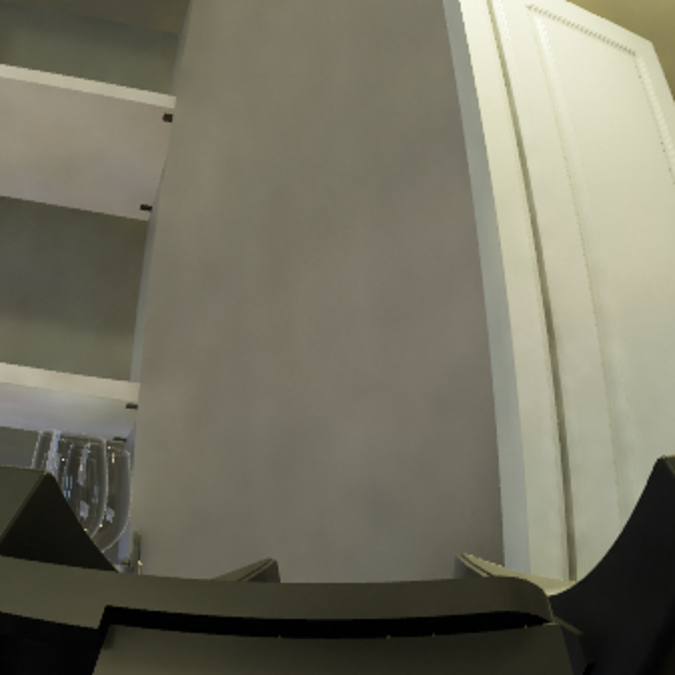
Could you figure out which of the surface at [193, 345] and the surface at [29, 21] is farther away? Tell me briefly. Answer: The surface at [29, 21] is deeper.
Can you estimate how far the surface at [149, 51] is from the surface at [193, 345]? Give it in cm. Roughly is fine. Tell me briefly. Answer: roughly 74 cm
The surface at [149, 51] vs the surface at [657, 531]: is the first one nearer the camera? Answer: no
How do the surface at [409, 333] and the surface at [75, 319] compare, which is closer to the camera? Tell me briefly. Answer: The surface at [409, 333] is nearer.
